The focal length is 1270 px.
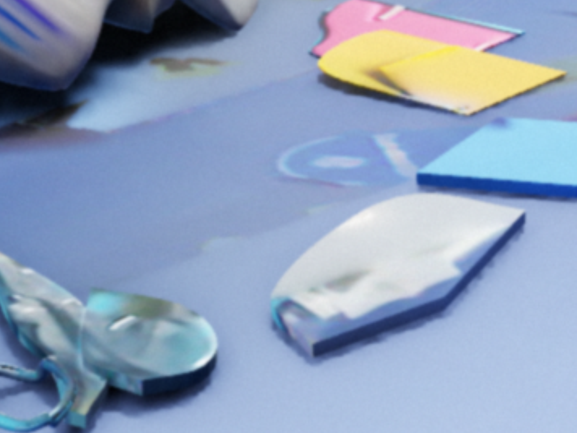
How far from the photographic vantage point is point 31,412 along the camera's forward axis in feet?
0.942

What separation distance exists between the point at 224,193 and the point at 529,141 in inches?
3.53

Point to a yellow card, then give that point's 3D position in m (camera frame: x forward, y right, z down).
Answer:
(464, 91), at (0.404, 0.056, -0.040)

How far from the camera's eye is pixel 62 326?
30.5cm

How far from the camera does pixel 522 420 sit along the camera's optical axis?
273mm

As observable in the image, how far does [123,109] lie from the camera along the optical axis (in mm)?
411

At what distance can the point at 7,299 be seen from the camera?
315 mm

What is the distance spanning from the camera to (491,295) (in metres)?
0.313

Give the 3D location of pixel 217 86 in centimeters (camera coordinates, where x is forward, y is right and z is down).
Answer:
(42.2, -2.3, -4.3)

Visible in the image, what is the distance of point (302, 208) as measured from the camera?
35.3 centimetres

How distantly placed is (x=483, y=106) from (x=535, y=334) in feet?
0.380

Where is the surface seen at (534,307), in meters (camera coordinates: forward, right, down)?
(0.307, 0.059, 0.022)

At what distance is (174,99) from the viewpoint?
41.5 centimetres
